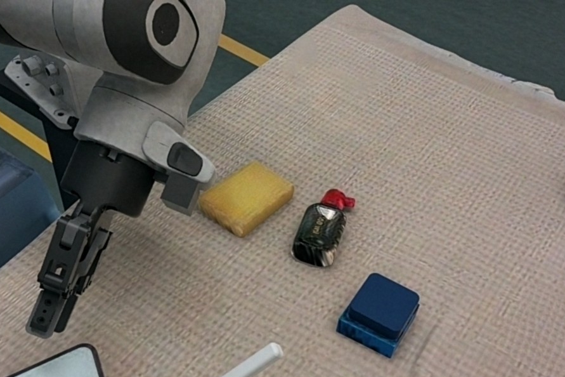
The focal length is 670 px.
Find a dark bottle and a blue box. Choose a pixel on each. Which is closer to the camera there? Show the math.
Dark bottle: at (328, 231), depth ~ 76.7 cm
Blue box: at (382, 304), depth ~ 69.3 cm
Compare the depths: 69.3 < 76.7
Answer: blue box
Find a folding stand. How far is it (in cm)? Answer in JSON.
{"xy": [238, 374], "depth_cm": 52.3}
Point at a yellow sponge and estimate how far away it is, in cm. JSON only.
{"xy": [267, 193], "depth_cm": 80.8}
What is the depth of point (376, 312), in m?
0.685
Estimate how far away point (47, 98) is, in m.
0.878
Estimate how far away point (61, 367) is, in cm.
59.8
